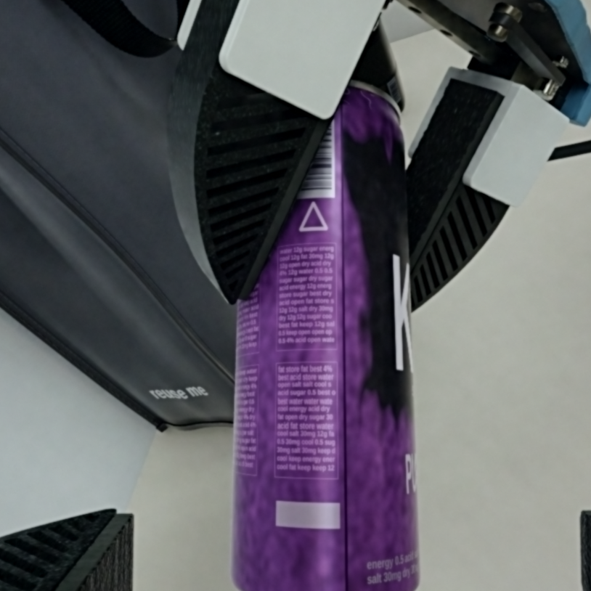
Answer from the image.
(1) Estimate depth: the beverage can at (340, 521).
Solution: 144 mm
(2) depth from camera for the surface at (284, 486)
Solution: 148 mm
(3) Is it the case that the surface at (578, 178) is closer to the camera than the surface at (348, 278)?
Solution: no
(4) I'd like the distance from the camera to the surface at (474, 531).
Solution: 372 mm
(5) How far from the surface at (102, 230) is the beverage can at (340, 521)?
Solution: 246 mm
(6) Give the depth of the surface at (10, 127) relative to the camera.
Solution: 284 mm
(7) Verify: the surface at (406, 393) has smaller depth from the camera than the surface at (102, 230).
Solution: yes
